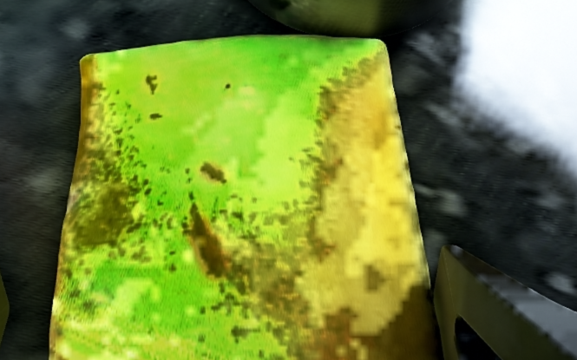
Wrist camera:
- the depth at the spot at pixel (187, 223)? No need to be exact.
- ~13 cm.
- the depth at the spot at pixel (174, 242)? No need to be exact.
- ~13 cm.
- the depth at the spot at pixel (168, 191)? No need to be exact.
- ~14 cm.
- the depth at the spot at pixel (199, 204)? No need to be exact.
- ~13 cm.
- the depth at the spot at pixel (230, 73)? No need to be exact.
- ~15 cm.
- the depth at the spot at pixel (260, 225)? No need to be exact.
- ~13 cm.
